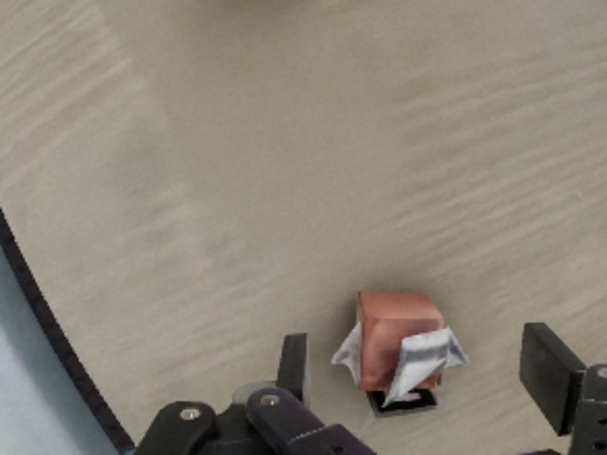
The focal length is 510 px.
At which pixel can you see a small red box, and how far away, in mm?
(413, 350), 160 mm

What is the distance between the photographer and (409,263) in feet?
0.633

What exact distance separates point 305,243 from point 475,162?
0.072 metres

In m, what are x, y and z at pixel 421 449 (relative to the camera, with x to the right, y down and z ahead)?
(0.051, 0.101, 0.210)

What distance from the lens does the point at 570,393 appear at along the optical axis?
0.386 feet

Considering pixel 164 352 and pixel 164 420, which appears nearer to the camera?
pixel 164 420

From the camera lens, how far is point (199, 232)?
19.2 cm

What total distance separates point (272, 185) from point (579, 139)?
12.3 centimetres

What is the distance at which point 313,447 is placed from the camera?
0.287 feet

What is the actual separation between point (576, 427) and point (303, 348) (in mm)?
80

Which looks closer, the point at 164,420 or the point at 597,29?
the point at 164,420

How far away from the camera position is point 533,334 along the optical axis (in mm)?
144

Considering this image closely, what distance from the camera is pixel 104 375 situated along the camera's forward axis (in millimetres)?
205

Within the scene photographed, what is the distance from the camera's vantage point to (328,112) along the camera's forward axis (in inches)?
7.19

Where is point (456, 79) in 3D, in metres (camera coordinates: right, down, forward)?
(0.056, -0.056, 0.179)

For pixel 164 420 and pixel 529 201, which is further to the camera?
pixel 529 201

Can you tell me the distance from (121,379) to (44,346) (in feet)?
0.417

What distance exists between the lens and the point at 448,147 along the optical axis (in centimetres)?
18.4
